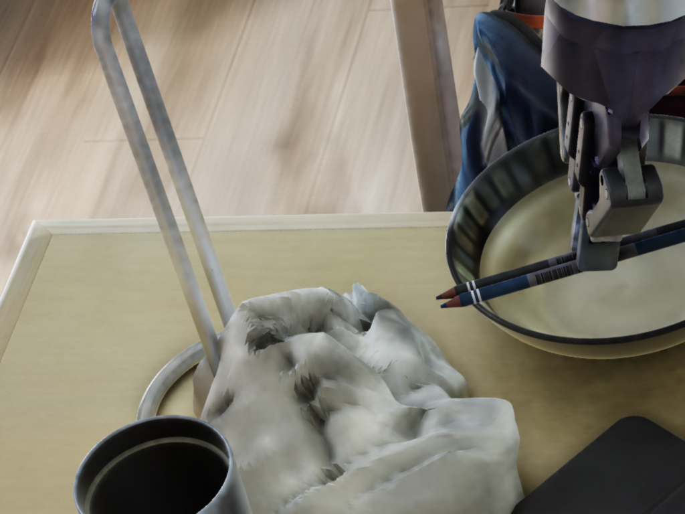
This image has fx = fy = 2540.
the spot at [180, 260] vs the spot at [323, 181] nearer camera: the spot at [180, 260]
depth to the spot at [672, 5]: 123 cm
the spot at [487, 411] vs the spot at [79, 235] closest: the spot at [487, 411]
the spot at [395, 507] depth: 137 cm
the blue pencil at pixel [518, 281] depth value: 138 cm
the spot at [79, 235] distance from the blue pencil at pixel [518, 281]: 39 cm
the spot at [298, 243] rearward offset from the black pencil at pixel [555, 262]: 23 cm
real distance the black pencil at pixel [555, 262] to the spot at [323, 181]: 151 cm
